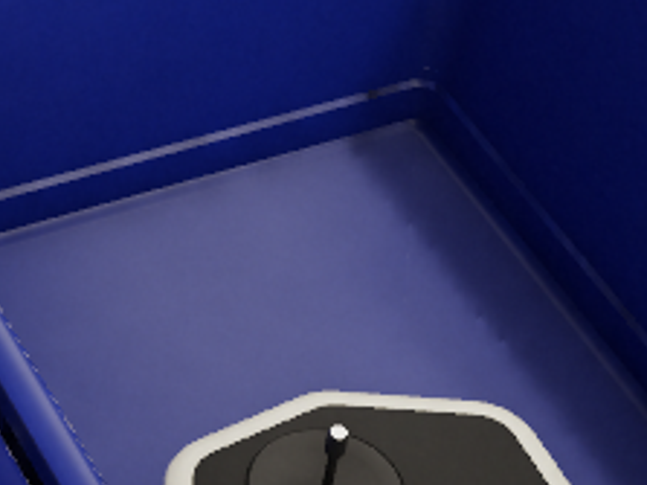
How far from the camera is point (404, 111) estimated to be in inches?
38.30

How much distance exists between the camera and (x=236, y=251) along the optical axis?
2.996 feet

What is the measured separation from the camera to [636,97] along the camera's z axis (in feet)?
2.818

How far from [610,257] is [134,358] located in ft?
0.575

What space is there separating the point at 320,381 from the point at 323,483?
0.106 meters

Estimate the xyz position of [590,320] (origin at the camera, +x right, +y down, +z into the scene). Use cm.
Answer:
(9.8, 2.9, 90.8)

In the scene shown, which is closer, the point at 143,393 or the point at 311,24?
the point at 143,393

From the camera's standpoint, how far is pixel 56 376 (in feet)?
2.813

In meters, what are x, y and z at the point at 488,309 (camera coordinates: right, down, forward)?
(0.061, 0.025, 0.909)

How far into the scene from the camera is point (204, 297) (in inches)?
35.20

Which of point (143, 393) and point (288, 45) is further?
point (288, 45)

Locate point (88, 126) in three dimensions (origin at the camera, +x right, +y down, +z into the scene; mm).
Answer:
(-85, -42, 894)

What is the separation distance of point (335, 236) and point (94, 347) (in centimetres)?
10.9

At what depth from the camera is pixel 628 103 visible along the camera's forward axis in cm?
86.4

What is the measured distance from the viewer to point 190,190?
93.3cm

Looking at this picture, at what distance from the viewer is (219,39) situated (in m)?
0.900

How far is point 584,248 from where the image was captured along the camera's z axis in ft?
2.973

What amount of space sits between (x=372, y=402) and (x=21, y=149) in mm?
171

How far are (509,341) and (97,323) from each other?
0.150 m

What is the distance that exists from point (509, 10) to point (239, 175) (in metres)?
0.121

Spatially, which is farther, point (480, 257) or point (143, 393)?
point (480, 257)
